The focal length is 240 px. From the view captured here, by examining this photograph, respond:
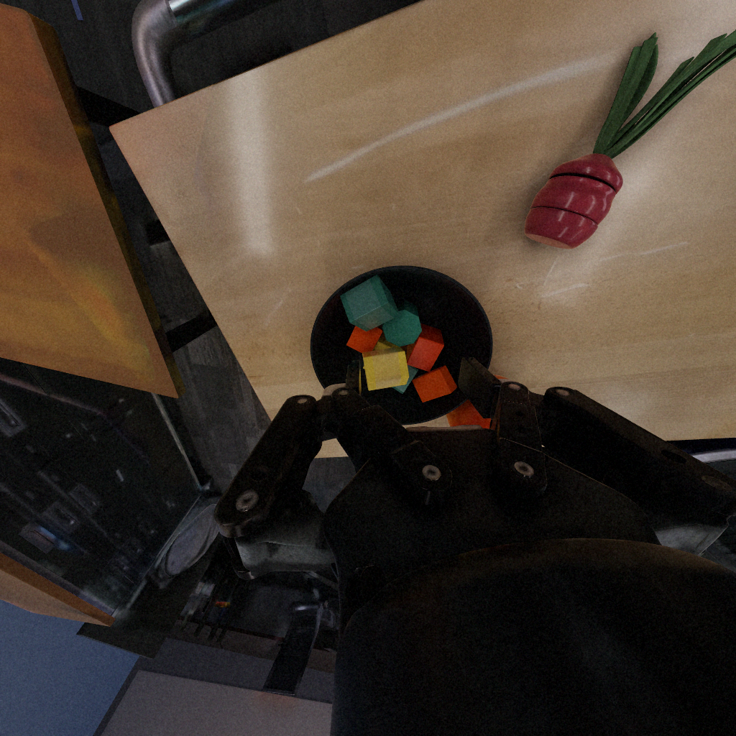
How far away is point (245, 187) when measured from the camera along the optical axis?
0.219 metres

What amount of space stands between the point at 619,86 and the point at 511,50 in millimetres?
81

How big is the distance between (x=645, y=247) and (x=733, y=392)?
0.238 meters

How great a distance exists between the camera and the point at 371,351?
24.3cm

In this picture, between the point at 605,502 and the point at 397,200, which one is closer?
the point at 605,502

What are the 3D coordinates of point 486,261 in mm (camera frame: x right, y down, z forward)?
(117, -105, 232)

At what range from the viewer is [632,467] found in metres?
0.078

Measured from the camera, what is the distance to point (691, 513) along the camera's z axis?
0.065 meters

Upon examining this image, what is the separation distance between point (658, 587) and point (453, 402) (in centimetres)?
23.5

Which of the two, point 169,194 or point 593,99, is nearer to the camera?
point 593,99

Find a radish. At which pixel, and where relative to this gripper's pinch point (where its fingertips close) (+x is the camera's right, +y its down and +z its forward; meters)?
[576, 191], offset (0.117, -0.123, -0.001)

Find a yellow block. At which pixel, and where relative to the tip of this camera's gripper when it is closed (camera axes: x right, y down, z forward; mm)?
[379, 376], offset (-17, 7, 59)

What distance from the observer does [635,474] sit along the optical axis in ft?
0.257

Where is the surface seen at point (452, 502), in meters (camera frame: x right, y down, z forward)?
(0.023, 0.036, 0.063)

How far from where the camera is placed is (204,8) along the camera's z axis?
17.9 cm

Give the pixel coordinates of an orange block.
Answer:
[426, 387]

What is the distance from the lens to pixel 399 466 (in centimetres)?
6.8

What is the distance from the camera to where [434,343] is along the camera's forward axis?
0.237 m

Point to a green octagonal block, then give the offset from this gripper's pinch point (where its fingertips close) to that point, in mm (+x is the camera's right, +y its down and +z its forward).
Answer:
(394, 334), offset (0, -35, 75)

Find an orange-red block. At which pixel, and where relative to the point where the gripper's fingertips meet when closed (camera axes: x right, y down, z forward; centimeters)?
(431, 346), offset (3.7, -2.3, 7.6)

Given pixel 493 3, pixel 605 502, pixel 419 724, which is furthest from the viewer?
pixel 493 3

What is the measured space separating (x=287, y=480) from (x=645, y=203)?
1.100ft
